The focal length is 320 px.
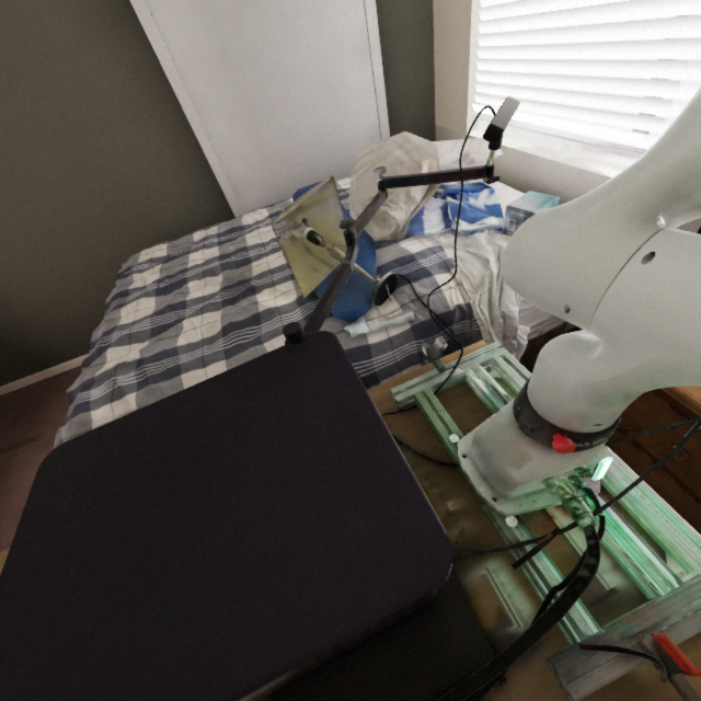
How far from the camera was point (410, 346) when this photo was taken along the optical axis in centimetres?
102.7

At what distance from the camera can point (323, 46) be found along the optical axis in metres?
1.639

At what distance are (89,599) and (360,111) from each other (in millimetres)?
2303

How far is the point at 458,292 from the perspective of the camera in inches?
41.39

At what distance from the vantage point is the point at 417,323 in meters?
1.029

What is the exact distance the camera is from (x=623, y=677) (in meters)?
0.391

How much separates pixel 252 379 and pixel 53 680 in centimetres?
35.6

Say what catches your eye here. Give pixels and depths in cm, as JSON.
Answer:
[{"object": "tube", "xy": [388, 322], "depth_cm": 100.9}, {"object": "yellowish square", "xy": [318, 237], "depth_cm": 103.9}]

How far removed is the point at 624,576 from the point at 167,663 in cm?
58.1

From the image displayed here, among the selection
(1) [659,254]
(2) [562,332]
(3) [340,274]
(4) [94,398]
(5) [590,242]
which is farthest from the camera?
(2) [562,332]

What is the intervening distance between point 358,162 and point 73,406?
1.359 meters

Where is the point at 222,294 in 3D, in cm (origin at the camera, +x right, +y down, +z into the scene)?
(-52.1, -23.0, 129.2)

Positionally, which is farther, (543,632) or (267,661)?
(543,632)

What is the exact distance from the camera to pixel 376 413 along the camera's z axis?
1.360ft

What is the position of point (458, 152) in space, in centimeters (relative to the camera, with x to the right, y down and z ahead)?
(48.5, -88.8, 142.1)

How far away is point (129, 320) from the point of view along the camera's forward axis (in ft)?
4.367

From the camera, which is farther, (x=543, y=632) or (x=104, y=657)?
(x=543, y=632)

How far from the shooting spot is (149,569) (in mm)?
345
